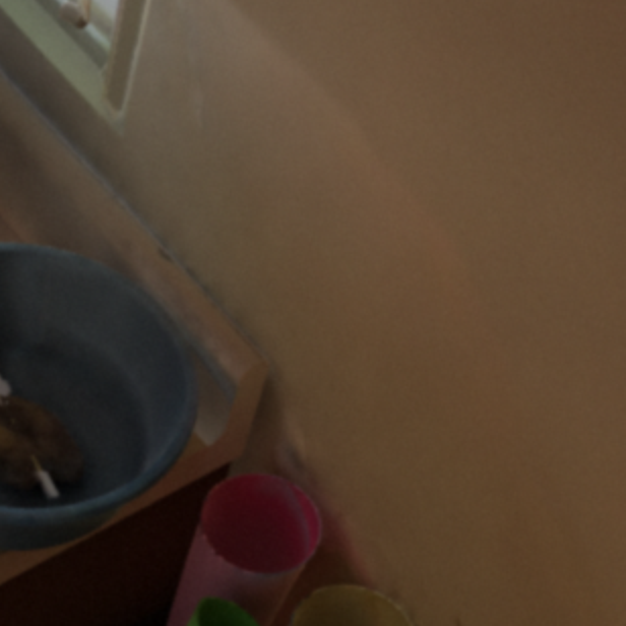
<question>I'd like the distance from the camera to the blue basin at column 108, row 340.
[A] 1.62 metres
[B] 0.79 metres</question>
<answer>A</answer>
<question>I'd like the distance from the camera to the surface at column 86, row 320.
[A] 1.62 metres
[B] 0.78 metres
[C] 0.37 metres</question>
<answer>A</answer>
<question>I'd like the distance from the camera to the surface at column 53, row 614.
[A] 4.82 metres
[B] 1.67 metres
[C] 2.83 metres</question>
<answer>B</answer>
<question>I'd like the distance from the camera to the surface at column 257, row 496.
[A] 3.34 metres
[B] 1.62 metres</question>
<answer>B</answer>
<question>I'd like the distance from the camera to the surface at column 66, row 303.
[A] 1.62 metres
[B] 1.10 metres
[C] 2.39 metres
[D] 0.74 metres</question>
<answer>A</answer>
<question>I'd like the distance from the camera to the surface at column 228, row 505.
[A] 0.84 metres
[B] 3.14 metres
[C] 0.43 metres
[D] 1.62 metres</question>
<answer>D</answer>
